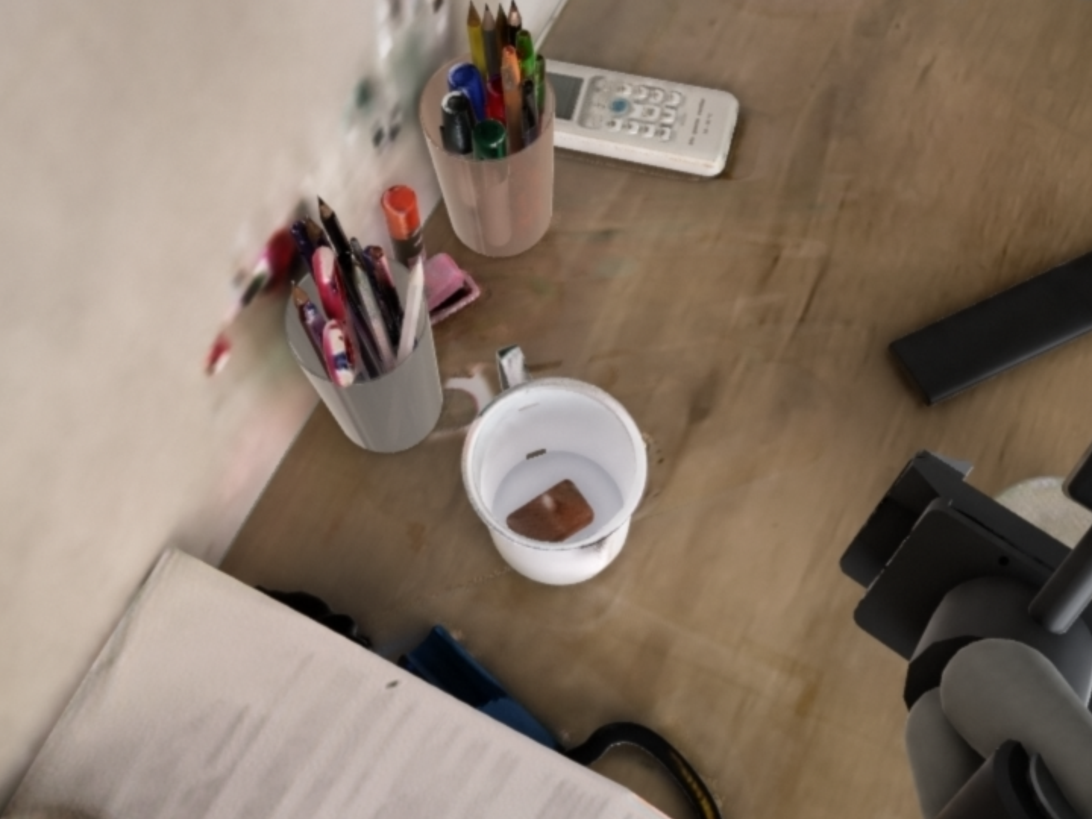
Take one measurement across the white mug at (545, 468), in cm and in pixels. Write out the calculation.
True size ≈ 8.6 cm
Opposite edges: (465, 441), (638, 501)
Size in the image = √((638 − 465)² + (501 − 441)²) = 183 px
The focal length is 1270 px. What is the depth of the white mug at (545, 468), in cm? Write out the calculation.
Depth = focal length × true size / size in the image = 1270 × 8.6 / 183 = 59.7 cm
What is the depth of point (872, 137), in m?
0.768
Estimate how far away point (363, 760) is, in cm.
56.1
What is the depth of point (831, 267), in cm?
73.4
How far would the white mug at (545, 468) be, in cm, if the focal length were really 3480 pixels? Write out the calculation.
Depth = focal length × true size / size in the image = 3480 × 8.6 / 183 = 163.5 cm
